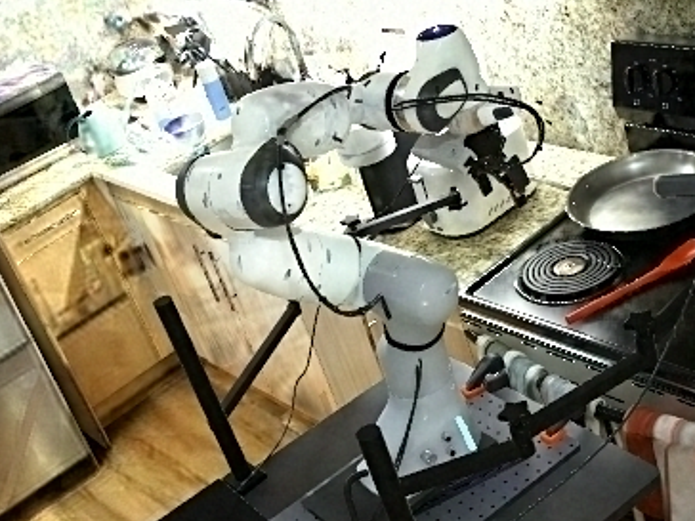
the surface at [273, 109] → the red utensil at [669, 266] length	95 cm
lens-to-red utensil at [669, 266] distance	221 cm
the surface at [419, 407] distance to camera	188 cm
